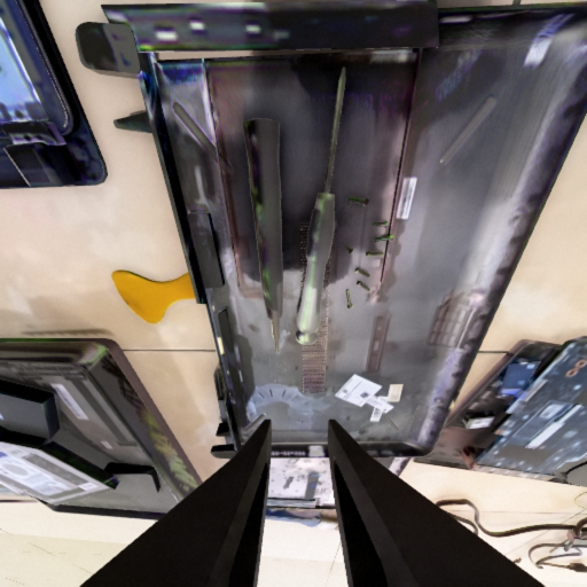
I'm trying to figure out if the dark screwdriver at (264,171) or the blue motherboard at (527,437) is closer to the camera. Which? dark screwdriver
What's the depth of the hard drive caddy at (56,483) in this frame (mm)? Just the number. 267
What distance is the dark laptop casing at (130,374) from the camera at (mm)? Just the number. 232
